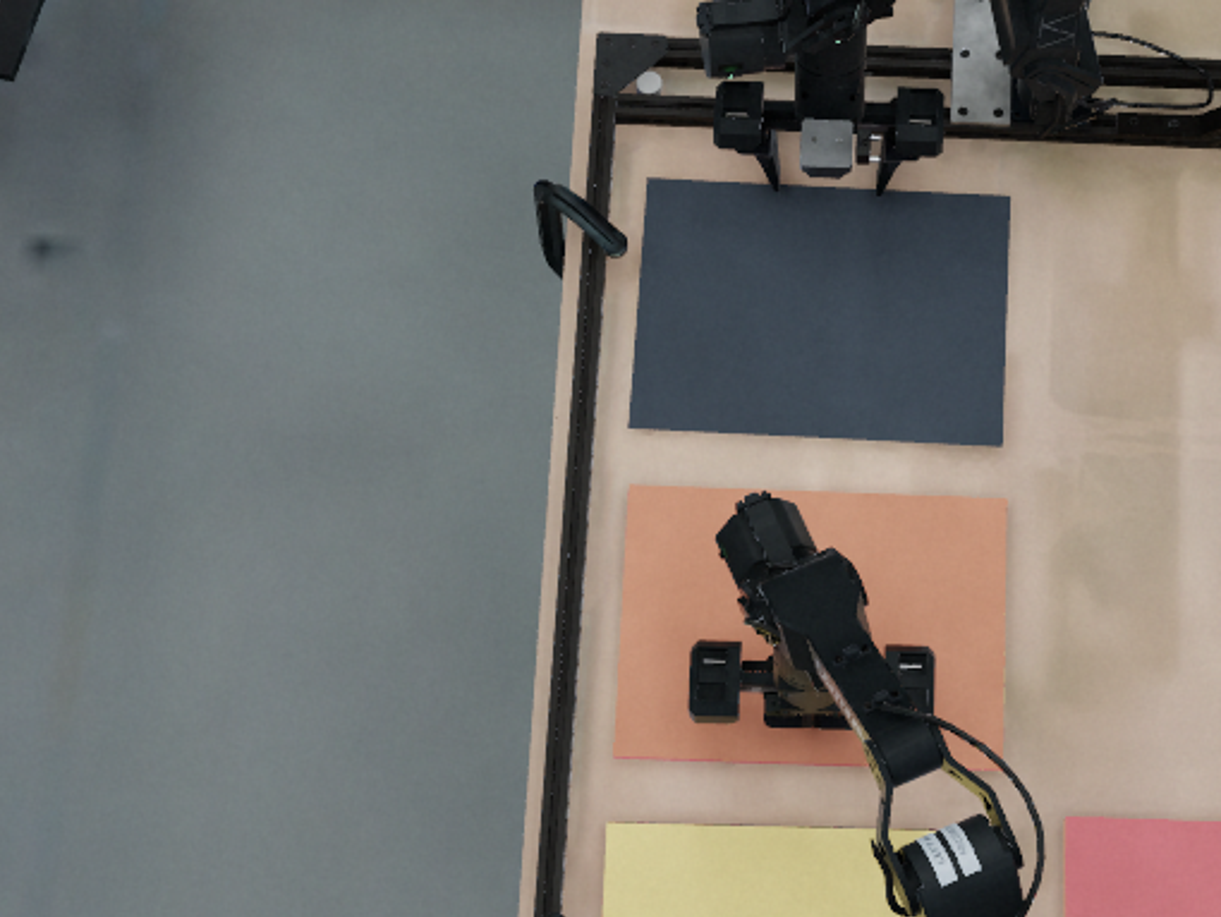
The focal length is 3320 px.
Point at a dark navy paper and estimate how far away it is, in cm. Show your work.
Pixel: (719, 329)
Edges: (637, 303), (1005, 321)
Size in the image = √((1005 − 637)² + (321 − 303)²) = 368 px
Actual size ≈ 30.3 cm
Depth = focal length × actual size ÷ size in the image = 3320 × 30.3 ÷ 368 = 273.4 cm
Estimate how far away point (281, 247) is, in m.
3.625
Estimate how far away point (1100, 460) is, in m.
2.691
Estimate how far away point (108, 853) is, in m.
3.382
